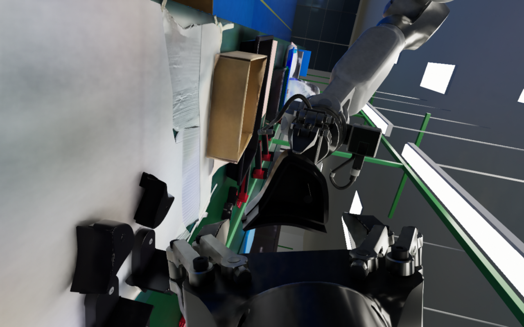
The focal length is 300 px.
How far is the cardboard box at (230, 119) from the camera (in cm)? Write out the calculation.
True size ≈ 24.3 cm
Endpoints: (224, 161), (241, 51)
Size in pixels = √((241 − 224)² + (161 − 51)²) = 111 px
Distance = focal length × true size / size in pixels = 300 × 24.3 / 111 = 65.7 cm
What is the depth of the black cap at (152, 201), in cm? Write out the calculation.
True size ≈ 6.4 cm
Endpoints: (145, 226), (160, 180)
Size in pixels = √((160 − 145)² + (226 − 180)²) = 48 px
Distance = focal length × true size / size in pixels = 300 × 6.4 / 48 = 40.0 cm
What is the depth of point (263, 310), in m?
0.082
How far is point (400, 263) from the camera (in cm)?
11.0
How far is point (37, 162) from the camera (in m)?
0.220
